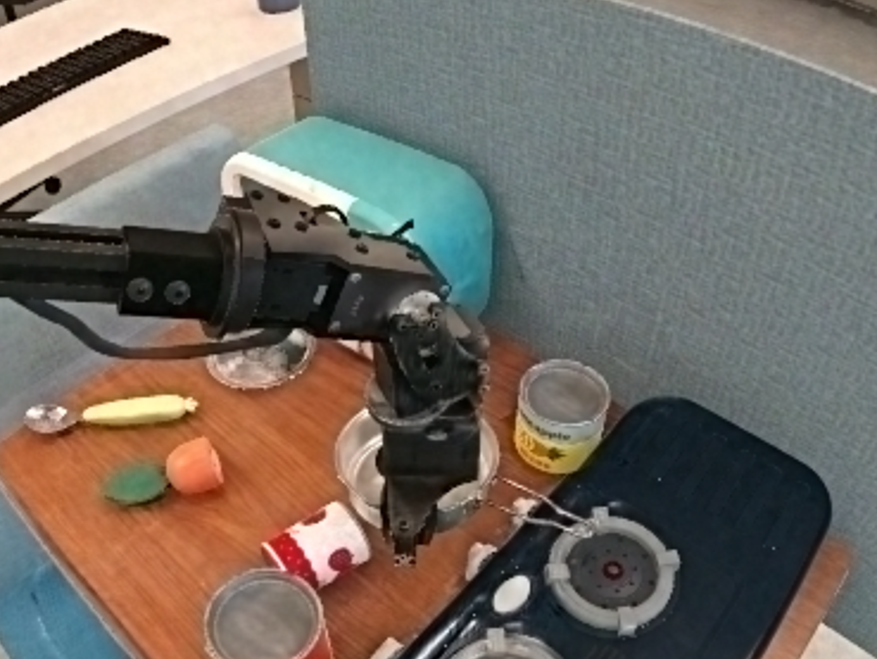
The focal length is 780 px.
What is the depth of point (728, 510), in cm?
48.5
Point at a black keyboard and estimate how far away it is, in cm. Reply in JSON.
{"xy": [65, 70], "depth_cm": 110.1}
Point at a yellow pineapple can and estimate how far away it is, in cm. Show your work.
Pixel: (562, 419)
Edges: (556, 472), (568, 359)
Apparent span = sqrt((568 - 556)**2 + (472 - 359)**2) = 114 px
True span ~ 8.5 cm
Depth = focal length * true span / apparent span = 780 * 8.5 / 114 = 58.2 cm
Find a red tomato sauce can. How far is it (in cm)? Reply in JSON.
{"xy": [279, 650], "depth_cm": 40.6}
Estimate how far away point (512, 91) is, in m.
0.52
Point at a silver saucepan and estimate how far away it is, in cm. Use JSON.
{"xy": [448, 515], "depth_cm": 43.7}
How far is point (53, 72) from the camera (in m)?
1.10
